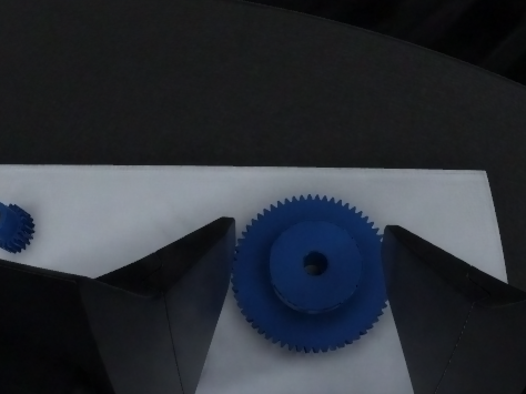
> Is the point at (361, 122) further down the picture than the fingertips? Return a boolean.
False
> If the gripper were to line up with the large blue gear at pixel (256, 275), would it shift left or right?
Left
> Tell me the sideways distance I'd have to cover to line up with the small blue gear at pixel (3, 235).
5.3 inches to the left
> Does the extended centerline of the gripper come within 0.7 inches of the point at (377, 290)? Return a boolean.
False
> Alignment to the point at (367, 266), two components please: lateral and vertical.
0.9 inches to the right, 0.9 inches down
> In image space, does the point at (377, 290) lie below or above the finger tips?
Below
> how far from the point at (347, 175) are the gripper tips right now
2.4 inches
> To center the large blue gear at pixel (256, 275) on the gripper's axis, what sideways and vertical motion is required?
0.7 inches to the left, 1.0 inches down
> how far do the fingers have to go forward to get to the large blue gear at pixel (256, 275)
0.6 inches
